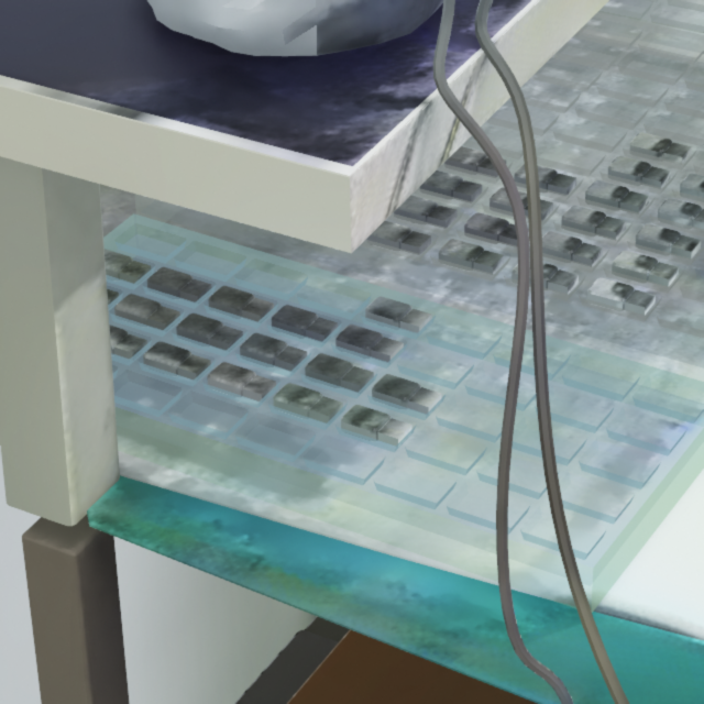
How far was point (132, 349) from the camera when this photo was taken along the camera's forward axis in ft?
3.70

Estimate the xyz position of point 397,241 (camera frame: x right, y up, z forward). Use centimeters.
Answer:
(2.2, 5.2, 118.0)

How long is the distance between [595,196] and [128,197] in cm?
25.0

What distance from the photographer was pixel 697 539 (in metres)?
1.05

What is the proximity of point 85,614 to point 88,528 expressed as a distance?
0.04 meters

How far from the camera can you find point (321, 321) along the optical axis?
1144 millimetres

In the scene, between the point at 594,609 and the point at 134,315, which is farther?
the point at 134,315

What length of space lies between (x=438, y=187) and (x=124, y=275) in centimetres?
16.2

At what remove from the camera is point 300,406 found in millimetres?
1087

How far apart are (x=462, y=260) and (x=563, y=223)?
0.200 ft

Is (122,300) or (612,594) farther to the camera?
(122,300)

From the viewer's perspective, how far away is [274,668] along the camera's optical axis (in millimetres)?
1334

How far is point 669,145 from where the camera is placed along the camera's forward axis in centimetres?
125.2

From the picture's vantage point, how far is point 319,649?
4.417 feet

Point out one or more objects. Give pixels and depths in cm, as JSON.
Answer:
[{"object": "dongle", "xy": [372, 424], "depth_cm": 107.4}]

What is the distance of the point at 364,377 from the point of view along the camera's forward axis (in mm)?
1106

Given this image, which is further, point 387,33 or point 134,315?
point 134,315

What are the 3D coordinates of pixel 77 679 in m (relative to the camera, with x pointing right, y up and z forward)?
(-0.124, -0.148, 1.127)
